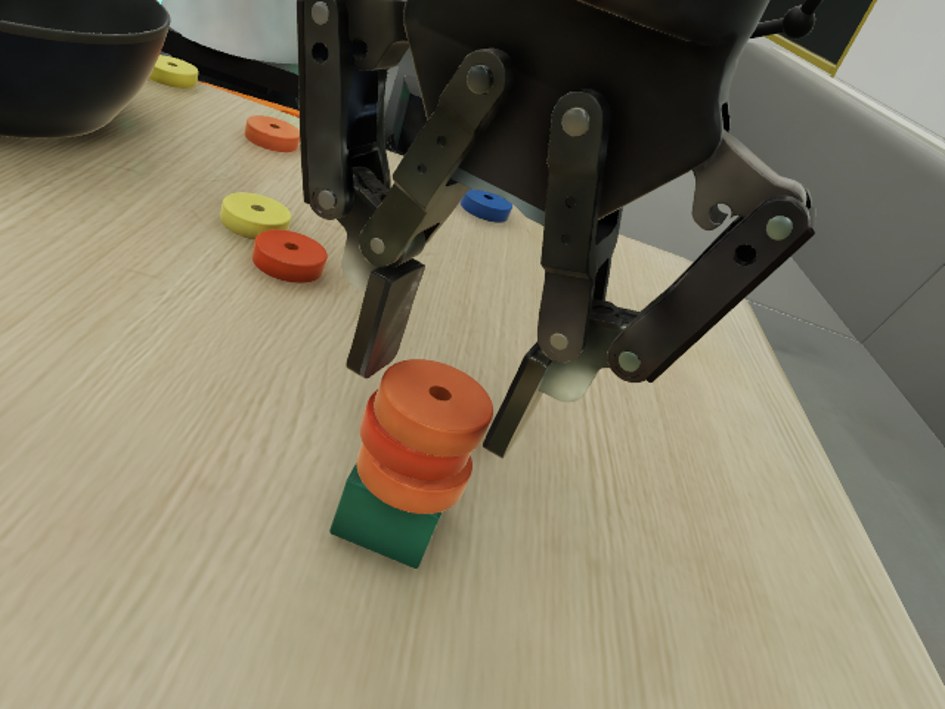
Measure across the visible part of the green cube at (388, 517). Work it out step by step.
Actual size ~ 3.1 cm
Opposite edges: (341, 497), (432, 536)
Size in pixels = sqrt((432 - 341)**2 + (536 - 497)**2) = 99 px
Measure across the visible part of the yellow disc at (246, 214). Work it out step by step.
Actual size ~ 3.5 cm
Opposite edges: (221, 208), (289, 225)
Size in pixels = sqrt((289 - 221)**2 + (225 - 208)**2) = 70 px
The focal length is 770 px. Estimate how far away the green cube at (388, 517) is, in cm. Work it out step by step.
Distance from the camera = focal length * actual size / size in pixels = 770 * 3.1 / 99 = 24.1 cm
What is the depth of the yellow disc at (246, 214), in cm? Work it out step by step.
Distance from the camera = focal length * actual size / size in pixels = 770 * 3.5 / 70 = 38.5 cm
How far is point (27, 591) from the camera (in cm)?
20.3
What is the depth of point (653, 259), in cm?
58.7
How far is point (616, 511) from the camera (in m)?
0.31
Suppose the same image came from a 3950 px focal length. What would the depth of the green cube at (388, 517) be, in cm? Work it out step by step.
Distance from the camera = focal length * actual size / size in pixels = 3950 * 3.1 / 99 = 123.7 cm
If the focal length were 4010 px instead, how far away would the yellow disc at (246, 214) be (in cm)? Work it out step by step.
Distance from the camera = focal length * actual size / size in pixels = 4010 * 3.5 / 70 = 200.5 cm
